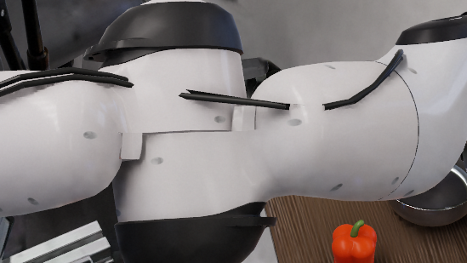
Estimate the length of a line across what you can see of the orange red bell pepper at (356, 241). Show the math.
Physical size ≈ 4.6 cm
Endpoints: (332, 241), (376, 241)
Size in the image = 376 - 332 = 44 px
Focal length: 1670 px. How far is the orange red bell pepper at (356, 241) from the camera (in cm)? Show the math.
Distance = focal length × physical size / size in the image = 1670 × 4.6 / 44 = 174.6 cm
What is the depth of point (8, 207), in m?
1.221
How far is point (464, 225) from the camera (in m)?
1.777
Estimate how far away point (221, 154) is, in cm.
124.6
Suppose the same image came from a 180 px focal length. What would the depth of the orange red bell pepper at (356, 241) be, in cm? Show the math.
Distance = focal length × physical size / size in the image = 180 × 4.6 / 44 = 18.8 cm
